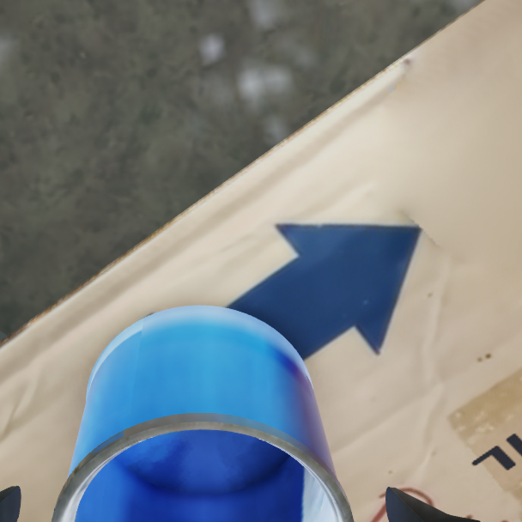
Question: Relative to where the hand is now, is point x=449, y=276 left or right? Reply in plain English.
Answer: To center on point x=449, y=276, the arm must translate right.

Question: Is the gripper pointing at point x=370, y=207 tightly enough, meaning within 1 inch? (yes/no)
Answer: No.

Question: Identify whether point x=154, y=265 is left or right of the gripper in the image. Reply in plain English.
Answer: With respect to the fingers, point x=154, y=265 is located on the left.

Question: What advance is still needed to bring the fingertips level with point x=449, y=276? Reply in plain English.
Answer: Point x=449, y=276 lies ahead of the gripper tips, along the gripper axis, by 0.02 meters.

